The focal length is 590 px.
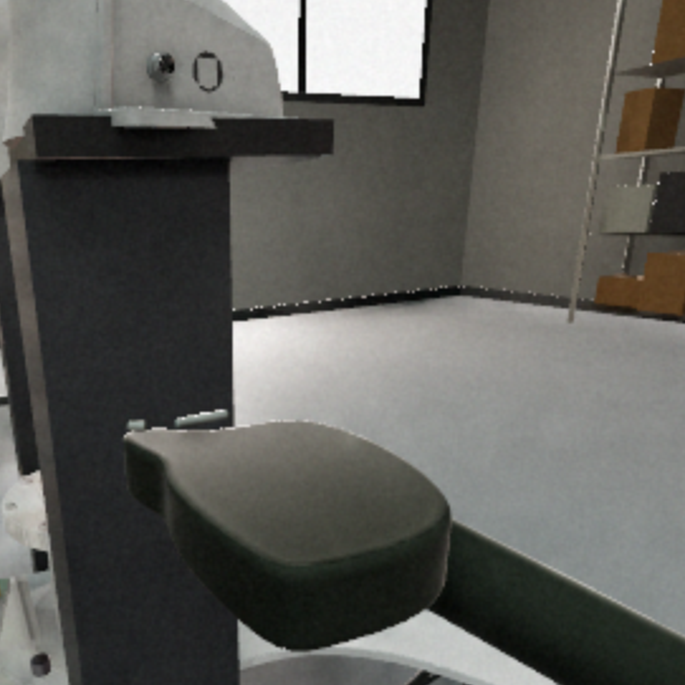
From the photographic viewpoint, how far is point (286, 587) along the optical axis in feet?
0.451

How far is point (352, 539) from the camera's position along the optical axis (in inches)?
6.04

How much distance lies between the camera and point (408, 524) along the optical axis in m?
0.164

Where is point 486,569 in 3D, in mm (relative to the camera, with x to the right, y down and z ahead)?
(38, 70, 183)

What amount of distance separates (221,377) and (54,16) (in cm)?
25.4

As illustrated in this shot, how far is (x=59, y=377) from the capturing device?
1.194 ft

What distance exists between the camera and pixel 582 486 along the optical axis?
1.725 metres

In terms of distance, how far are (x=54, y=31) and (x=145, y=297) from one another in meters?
0.168

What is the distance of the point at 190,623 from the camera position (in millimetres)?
457

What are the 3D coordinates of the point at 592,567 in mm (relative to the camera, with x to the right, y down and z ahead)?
(474, 480, 1327)

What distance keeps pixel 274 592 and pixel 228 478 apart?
2.07 inches

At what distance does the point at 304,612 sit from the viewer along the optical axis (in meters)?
0.139

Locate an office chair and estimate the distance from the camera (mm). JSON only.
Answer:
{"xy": [372, 532], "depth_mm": 158}

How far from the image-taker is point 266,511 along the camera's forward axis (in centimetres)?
16.4
